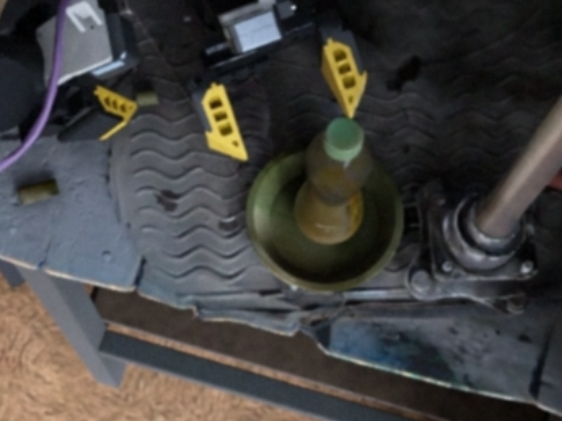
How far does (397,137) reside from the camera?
3.666 feet

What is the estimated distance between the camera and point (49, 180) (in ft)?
3.56

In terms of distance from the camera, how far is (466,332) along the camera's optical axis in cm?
106.8

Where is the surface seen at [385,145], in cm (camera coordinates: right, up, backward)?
(9.4, 5.8, -111.5)

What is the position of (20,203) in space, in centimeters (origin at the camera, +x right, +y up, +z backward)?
(-22.5, 0.6, -108.4)

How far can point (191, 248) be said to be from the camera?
1.08 metres

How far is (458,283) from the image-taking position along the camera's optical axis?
104.3cm

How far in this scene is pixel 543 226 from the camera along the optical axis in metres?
1.09

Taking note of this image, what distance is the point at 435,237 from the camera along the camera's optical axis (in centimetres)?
101.9

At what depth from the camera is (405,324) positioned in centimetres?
106.9

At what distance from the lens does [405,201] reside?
3.607 ft

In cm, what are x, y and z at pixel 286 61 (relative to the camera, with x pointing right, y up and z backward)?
(0.5, 13.6, -113.7)
